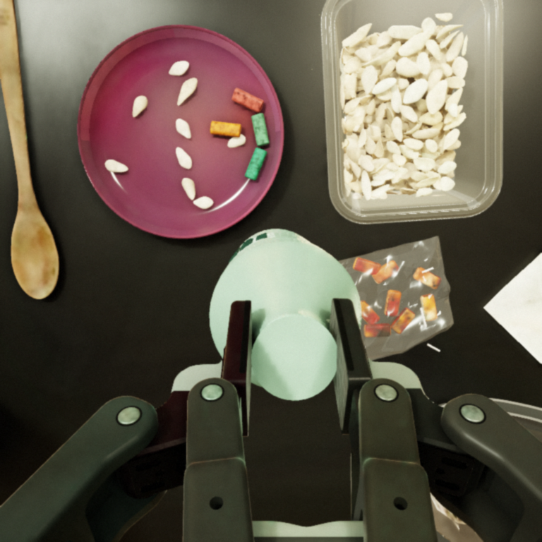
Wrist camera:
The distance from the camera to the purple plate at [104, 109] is 436 mm.
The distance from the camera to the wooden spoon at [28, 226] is 451 mm.
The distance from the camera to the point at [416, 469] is 88 mm.
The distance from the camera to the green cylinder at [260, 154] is 432 mm.
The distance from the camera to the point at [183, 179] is 440 mm.
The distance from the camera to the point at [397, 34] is 394 mm.
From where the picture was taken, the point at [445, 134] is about 418 mm away.
